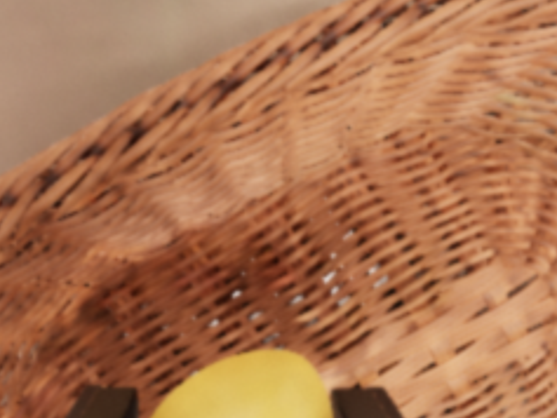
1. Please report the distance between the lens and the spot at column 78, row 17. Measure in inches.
7.2in
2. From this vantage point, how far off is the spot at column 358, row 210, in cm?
16.5cm
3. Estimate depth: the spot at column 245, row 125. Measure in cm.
10.9cm
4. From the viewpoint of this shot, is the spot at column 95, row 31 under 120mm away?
nope
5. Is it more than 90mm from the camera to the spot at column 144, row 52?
yep
